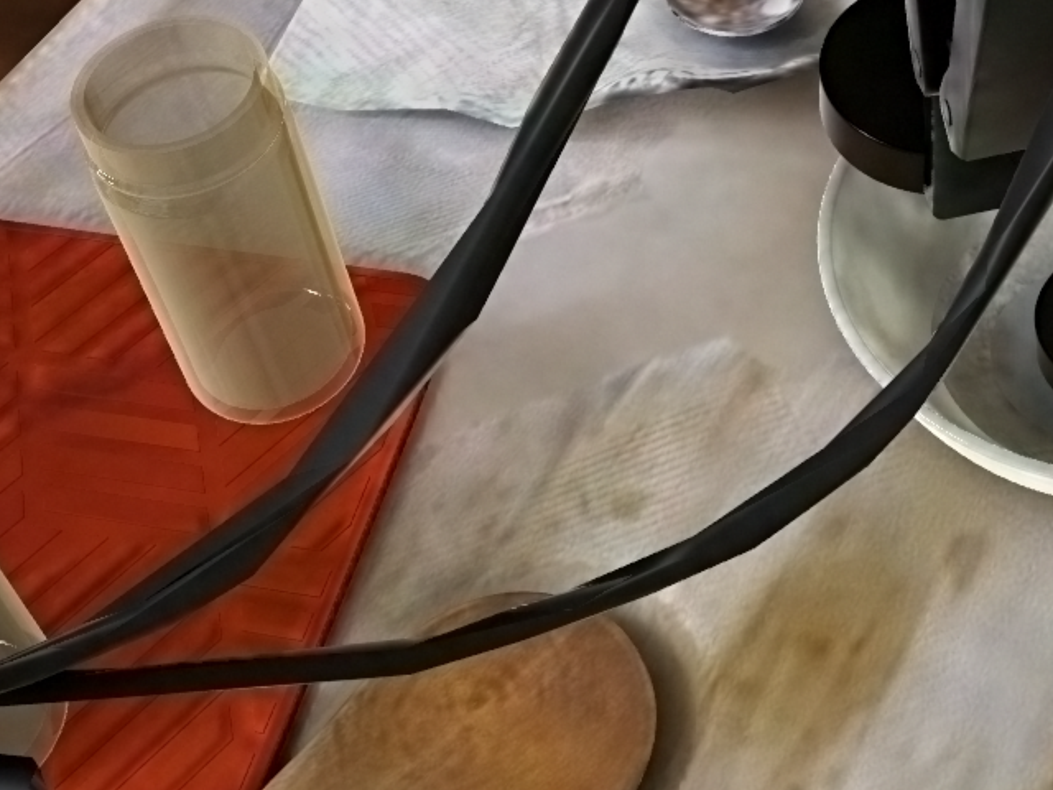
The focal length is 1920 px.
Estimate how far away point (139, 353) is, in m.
0.51
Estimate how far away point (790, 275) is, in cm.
52.2
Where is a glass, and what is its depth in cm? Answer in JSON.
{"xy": [219, 270], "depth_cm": 44.7}
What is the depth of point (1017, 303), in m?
0.51
